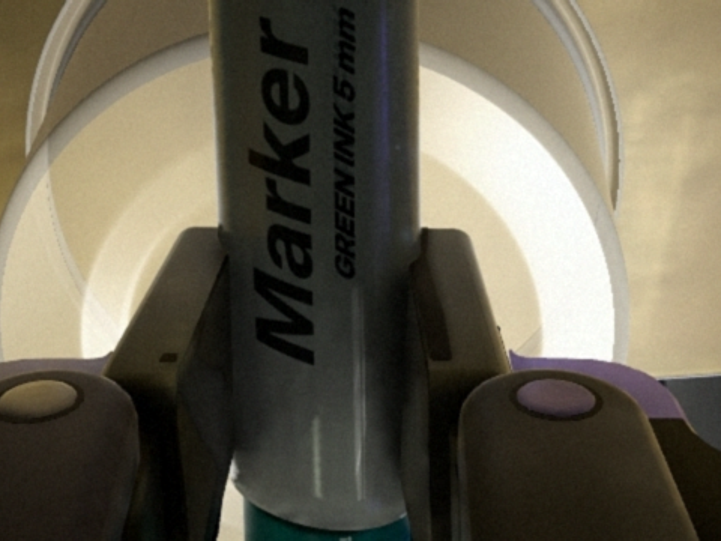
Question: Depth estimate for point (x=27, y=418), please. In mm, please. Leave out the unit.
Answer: 62

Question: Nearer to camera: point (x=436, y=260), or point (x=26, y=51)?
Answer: point (x=436, y=260)

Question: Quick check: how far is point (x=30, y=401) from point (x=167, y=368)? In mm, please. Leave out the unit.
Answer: 13

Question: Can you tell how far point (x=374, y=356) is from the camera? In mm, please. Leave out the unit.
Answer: 94

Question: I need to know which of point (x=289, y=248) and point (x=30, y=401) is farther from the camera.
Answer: point (x=289, y=248)

